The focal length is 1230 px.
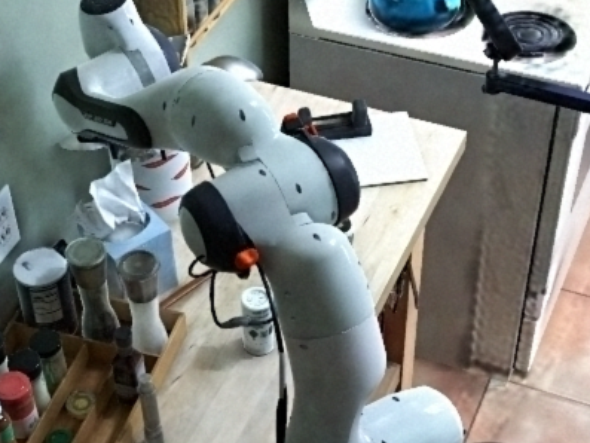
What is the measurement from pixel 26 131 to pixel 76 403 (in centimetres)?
42.8

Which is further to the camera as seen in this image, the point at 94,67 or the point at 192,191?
the point at 94,67

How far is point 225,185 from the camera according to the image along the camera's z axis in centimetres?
139.4

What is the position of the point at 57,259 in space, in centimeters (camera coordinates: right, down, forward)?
(-37.4, 5.9, 191.5)

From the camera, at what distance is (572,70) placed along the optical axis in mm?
2491

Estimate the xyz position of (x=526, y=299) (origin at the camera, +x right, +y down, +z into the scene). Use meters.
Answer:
(0.543, 0.183, 2.902)

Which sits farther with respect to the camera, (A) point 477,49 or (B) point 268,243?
(A) point 477,49

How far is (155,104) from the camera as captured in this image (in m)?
1.51

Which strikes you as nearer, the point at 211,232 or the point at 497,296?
the point at 211,232

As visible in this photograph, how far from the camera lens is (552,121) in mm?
2541

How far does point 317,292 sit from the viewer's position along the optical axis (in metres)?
1.35

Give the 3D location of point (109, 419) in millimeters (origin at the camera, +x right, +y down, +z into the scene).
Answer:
(-283, 302, 1855)

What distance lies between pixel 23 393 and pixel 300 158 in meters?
0.61

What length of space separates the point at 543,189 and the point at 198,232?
1448 mm

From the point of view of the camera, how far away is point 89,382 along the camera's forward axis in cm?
191.0

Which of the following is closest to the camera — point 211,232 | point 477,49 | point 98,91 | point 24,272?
point 211,232

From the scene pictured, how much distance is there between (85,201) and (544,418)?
1408 mm

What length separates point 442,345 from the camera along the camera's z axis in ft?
10.12

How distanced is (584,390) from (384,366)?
5.899 ft

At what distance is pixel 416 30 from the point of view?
2571 millimetres

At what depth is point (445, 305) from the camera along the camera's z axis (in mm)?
2991

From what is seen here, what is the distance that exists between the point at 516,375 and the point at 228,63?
55.37 inches

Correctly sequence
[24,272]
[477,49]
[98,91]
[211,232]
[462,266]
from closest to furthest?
1. [211,232]
2. [98,91]
3. [24,272]
4. [477,49]
5. [462,266]
